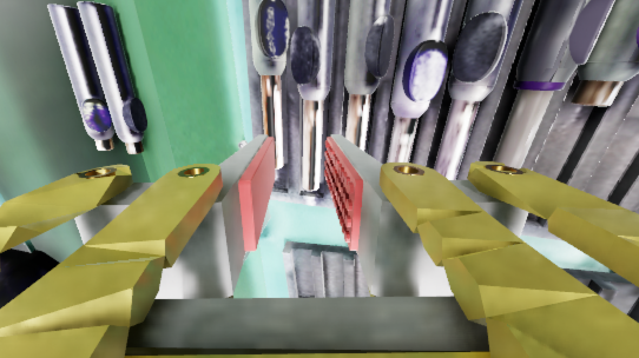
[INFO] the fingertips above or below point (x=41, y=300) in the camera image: Above
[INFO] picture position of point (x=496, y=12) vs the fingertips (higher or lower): Higher
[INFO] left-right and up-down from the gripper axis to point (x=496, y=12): Right: 0.111 m and up: 0.074 m
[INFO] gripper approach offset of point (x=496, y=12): 0.037 m
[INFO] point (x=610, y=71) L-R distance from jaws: Right: 0.177 m
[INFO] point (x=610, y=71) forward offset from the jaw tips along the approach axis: 0.029 m
